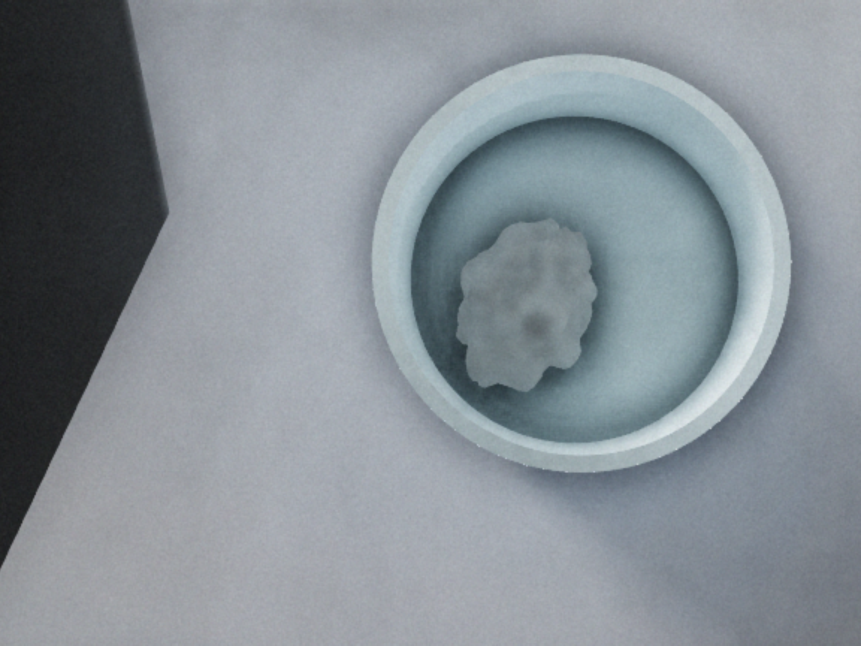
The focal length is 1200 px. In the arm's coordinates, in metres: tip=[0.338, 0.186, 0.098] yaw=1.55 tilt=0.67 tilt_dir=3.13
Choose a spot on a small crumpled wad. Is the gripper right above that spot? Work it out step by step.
Small crumpled wad: pixel (537, 308)
Going straight down, the gripper lands at: (541, 139)
Offset right in the picture ≈ -0.001 m
Offset up in the picture ≈ -0.019 m
Picture right, in the arm's axes = (cos(yaw), sin(yaw)) = (cos(1.55), sin(1.55)) = (0.021, 1.000)
Picture up, in the arm's axes = (-sin(yaw), cos(yaw)) = (-1.000, 0.021)
Move = offset right * picture right + offset up * picture up = -0.001 * (0.021, 1.000) + (-0.019) * (-1.000, 0.021) = (0.019, -0.001) m
Target = tip + move = (0.338, 0.186) + (0.019, -0.001) = (0.357, 0.185) m
Length of the move = sqrt(0.019^2 + (-0.001)^2) = 0.019 m
Lined up (within 0.02 m)? 0.019 < 0.02, so yes
